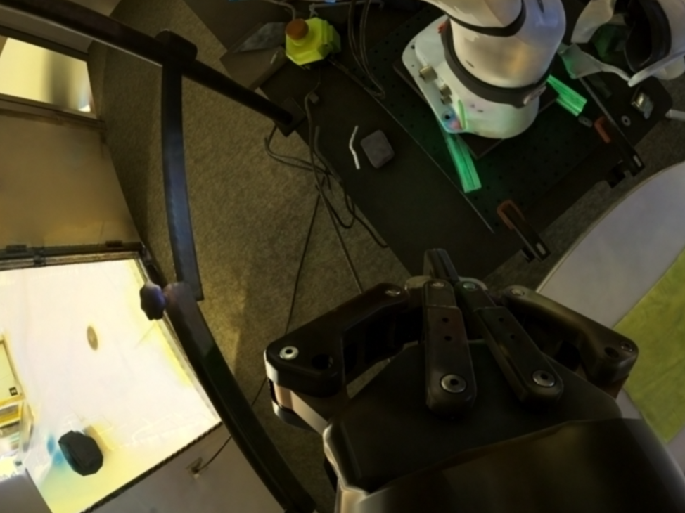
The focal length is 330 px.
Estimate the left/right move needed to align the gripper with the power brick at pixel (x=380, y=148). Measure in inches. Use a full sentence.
Lining my fingers up with the power brick at pixel (x=380, y=148) takes a sideways move of 0.9 inches left.
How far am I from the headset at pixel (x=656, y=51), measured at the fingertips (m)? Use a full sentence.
The Euclidean distance from the gripper fingertips to the headset at pixel (x=656, y=51) is 0.364 meters.
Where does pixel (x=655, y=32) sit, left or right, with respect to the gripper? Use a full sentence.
For alignment with pixel (x=655, y=32), the direction of travel is right.
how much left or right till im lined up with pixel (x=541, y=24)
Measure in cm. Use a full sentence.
Laterally, pixel (x=541, y=24) lies away from the gripper tips by 10.2 centimeters right.
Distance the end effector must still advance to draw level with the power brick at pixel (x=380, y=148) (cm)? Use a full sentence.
The forward offset of the power brick at pixel (x=380, y=148) from the gripper's fingertips along the tool axis is 37.7 centimeters.
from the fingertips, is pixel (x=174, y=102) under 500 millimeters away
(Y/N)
Y
